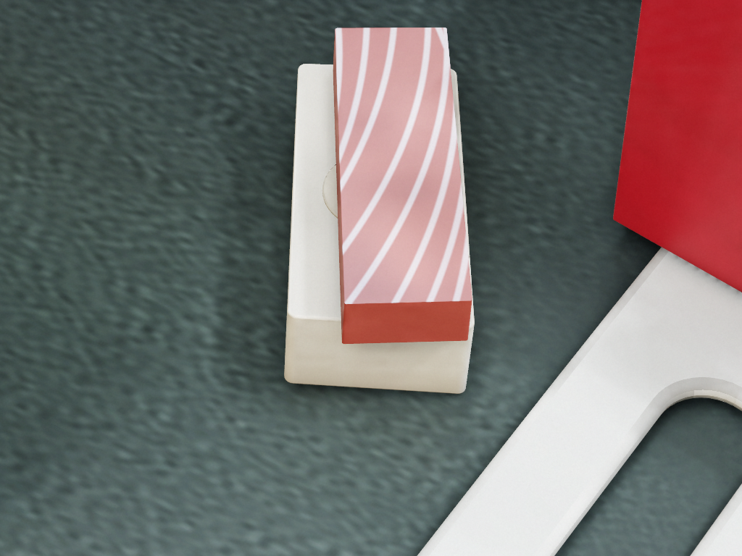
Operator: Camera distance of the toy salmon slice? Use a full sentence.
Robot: The estimated depth of the toy salmon slice from the camera is 535 millimeters.
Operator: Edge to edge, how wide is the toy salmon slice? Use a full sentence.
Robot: The true width of the toy salmon slice is 25 millimeters.
